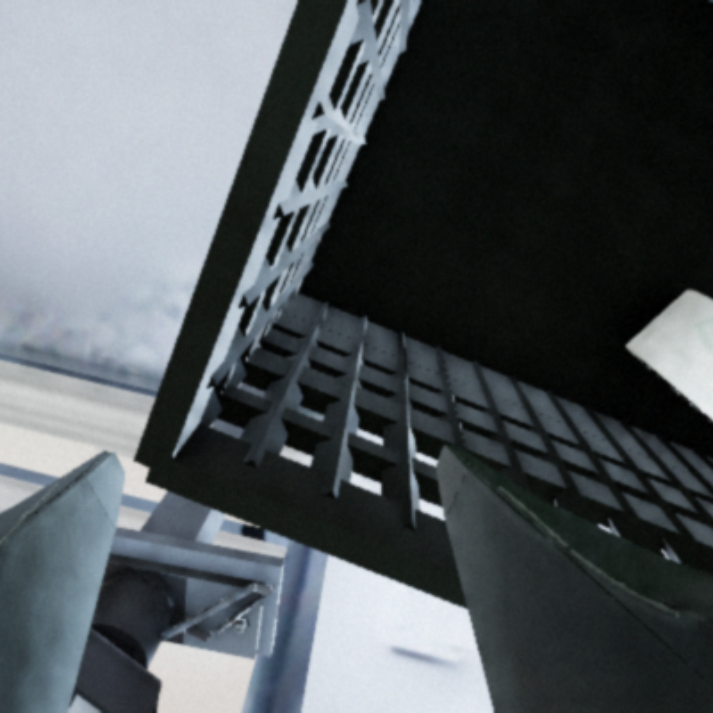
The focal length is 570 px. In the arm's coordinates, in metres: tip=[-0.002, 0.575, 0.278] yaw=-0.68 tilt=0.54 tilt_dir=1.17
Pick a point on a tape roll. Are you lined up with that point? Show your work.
Tape roll: at (696, 352)
Where the gripper would land: (357, 253)
Error right in the picture: about 0.212 m
Error up in the picture: about -0.044 m
Picture right, in the arm's axes = (cos(yaw), sin(yaw)) = (cos(-0.68), sin(-0.68)) = (0.778, -0.629)
Picture up, in the arm's axes = (-sin(yaw), cos(yaw)) = (0.629, 0.778)
Move = error right * picture right + error up * picture up = 0.212 * (0.778, -0.629) + (-0.044) * (0.629, 0.778) = (0.137, -0.168) m
Goal = tip + move = (-0.002, 0.575) + (0.137, -0.168) = (0.135, 0.407) m
Length of the move = sqrt(0.137^2 + (-0.168)^2) = 0.217 m
Lined up (within 0.02 m)? 0.217 >= 0.02, so no
